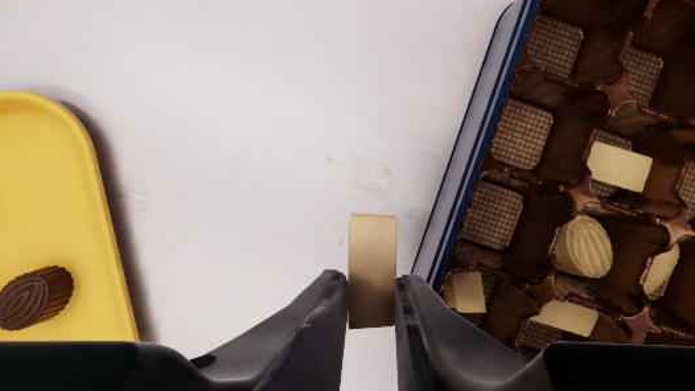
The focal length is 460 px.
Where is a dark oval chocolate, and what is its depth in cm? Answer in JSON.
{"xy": [44, 297], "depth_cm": 22.0}
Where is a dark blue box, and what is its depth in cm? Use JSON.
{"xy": [496, 56], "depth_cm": 20.9}
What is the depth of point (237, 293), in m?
0.244
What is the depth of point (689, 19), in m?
0.196
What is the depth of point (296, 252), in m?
0.243
